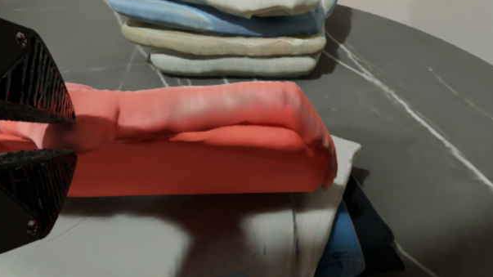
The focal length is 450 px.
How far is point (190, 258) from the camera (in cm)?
29.6
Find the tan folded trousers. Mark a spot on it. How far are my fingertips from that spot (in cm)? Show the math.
Where the fingertips would meet: pixel (65, 135), depth: about 19.1 cm
Tan folded trousers: pixel (187, 45), depth: about 58.4 cm
Forward = object depth - fingertip depth = 58.4 - 19.1 = 39.3 cm
Right of the fingertips: about -2.0 cm
Down from the fingertips: about -14.8 cm
Straight-line distance = sqrt(forward^2 + right^2 + down^2) = sqrt(39.3^2 + (-2.0)^2 + (-14.8)^2) = 42.0 cm
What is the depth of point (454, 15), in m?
1.04
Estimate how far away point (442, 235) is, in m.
0.41
